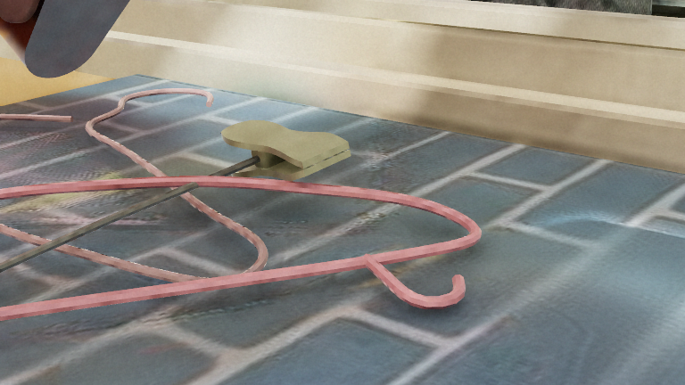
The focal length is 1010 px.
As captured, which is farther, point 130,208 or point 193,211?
point 193,211

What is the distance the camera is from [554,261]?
0.298 m

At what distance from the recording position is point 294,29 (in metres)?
0.503

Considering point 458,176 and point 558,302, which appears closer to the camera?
point 558,302

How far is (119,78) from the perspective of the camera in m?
0.557

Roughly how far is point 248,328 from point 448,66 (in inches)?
8.47

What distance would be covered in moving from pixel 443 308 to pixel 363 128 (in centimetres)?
18.6

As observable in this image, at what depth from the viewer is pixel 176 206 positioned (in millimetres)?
358

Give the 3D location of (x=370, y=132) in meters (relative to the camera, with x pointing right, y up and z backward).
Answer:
(0.012, 0.026, -0.437)

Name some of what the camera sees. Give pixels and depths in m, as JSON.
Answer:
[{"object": "pink wire hanger", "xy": [445, 211], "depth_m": 0.317}, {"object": "olive-green clothes hanger", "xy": [295, 147], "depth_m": 0.317}]

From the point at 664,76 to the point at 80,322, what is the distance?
236 millimetres

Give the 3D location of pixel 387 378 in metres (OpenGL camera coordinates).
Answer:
(0.011, -0.044, -0.238)

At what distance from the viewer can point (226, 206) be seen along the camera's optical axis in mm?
355

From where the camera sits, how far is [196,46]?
54.1cm

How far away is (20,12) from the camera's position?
0.227m

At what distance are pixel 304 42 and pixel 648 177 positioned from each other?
199mm

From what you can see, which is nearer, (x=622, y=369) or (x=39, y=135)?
(x=622, y=369)

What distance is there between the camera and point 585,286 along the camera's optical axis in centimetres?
28.1
